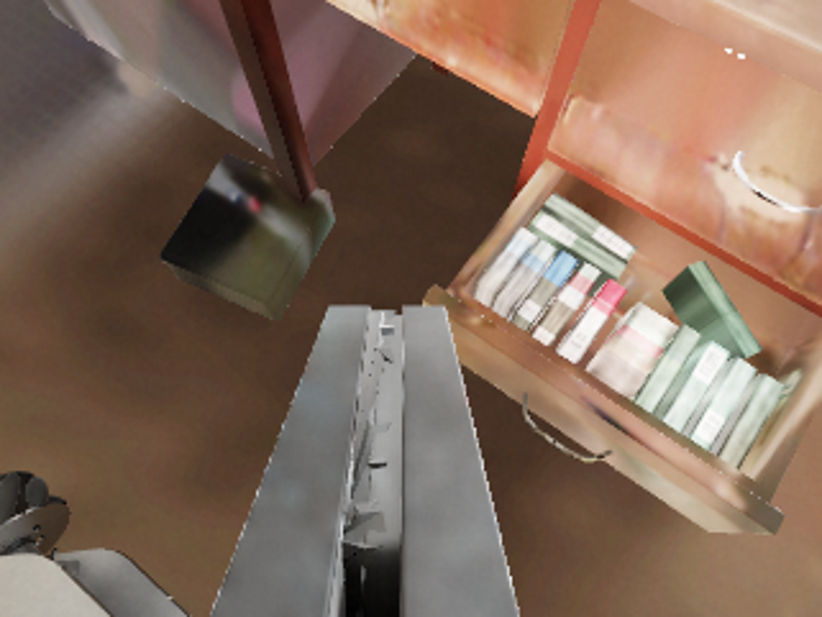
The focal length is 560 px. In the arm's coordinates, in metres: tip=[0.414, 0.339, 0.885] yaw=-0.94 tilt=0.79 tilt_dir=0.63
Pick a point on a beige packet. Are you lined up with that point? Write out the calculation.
Beige packet: pixel (623, 364)
Spot straight below the gripper: (403, 513)
Gap right in the image ≈ 0.191 m
Gap up in the image ≈ 0.111 m
Image right, in the arm's axes = (cos(yaw), sin(yaw)) = (cos(-0.94), sin(-0.94)) = (0.590, -0.808)
Image up, in the arm's axes = (-sin(yaw), cos(yaw)) = (0.808, 0.590)
Move = gap right × image right + gap up × image up = 0.191 × (0.590, -0.808) + 0.111 × (0.808, 0.590) = (0.202, -0.089) m
Goal = tip + move = (0.414, 0.339) + (0.202, -0.089) = (0.616, 0.250) m
Length of the move = √(0.202² + (-0.089)²) = 0.221 m
Lined up (within 0.02 m)? 0.221 ≥ 0.02, so no
